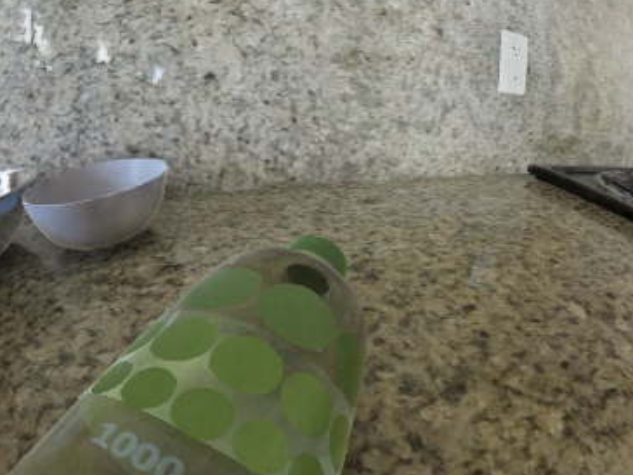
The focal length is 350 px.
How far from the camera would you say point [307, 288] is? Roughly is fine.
12 cm.
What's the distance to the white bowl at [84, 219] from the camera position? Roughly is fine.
26 cm.
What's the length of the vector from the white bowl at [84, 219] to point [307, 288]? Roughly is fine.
24 cm.
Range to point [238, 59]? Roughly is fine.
40 cm.
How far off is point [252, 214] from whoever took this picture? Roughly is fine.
40 cm.
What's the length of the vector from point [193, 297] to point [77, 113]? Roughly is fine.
41 cm.
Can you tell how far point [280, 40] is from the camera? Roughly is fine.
40 cm.
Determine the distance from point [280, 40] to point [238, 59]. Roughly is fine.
6 cm.
